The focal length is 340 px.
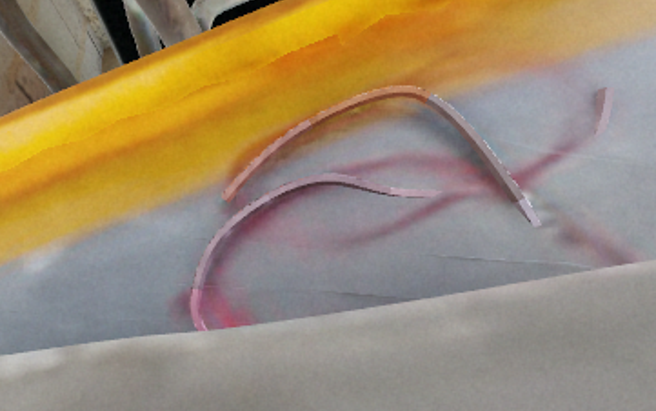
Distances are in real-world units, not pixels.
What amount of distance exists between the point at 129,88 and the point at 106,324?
8.0cm

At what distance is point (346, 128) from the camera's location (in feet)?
0.36

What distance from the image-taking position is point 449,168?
10.6 cm

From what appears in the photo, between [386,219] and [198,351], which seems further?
[386,219]

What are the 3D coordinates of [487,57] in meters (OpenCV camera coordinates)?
(0.047, -0.048, 0.117)

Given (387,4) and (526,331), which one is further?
(387,4)

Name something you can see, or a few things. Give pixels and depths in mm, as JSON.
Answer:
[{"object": "pinkish cord", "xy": [373, 95], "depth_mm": 107}]

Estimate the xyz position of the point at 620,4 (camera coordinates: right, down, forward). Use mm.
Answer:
(86, -64, 123)

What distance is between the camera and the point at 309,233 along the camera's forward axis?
0.10 meters

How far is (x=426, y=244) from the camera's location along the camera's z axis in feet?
0.33

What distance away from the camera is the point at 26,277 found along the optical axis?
101 mm

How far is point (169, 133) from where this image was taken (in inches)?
4.40

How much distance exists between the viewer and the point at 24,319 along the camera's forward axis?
0.318 ft

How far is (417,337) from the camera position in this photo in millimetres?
52

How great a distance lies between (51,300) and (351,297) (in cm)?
9.8

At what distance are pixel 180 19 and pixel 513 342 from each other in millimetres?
182
